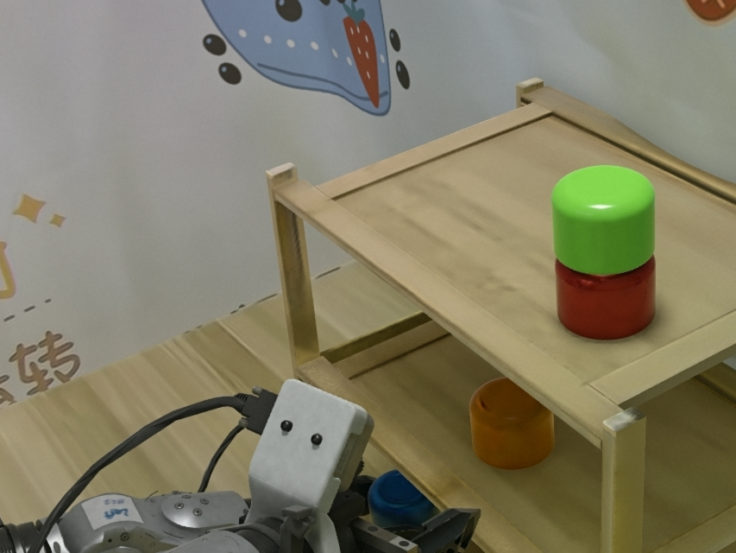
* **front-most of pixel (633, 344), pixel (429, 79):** pixel (633, 344)
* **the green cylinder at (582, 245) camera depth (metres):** 0.636
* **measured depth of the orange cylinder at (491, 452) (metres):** 0.792
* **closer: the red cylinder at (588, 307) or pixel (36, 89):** red cylinder at (588, 307)
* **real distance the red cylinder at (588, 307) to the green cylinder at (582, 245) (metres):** 0.036
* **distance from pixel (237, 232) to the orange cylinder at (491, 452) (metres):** 0.521
